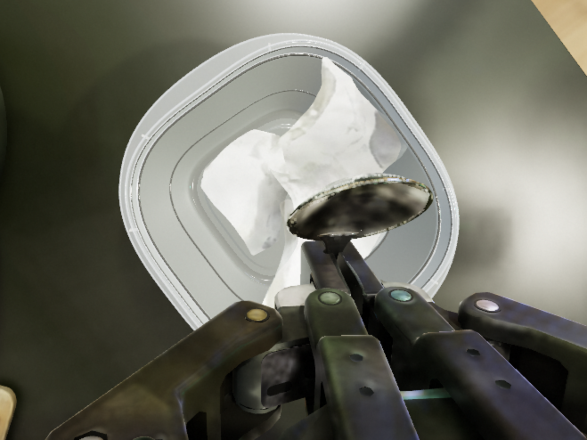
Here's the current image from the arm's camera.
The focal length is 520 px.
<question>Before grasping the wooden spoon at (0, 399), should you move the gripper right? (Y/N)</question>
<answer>N</answer>
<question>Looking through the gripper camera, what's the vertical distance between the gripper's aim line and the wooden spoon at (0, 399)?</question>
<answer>Down 0.159 metres</answer>
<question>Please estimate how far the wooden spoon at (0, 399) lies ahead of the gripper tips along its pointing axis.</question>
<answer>Roughly 0.151 metres</answer>
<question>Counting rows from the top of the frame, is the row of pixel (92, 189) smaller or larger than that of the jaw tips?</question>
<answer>Smaller</answer>
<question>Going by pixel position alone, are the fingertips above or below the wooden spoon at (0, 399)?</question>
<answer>Above</answer>
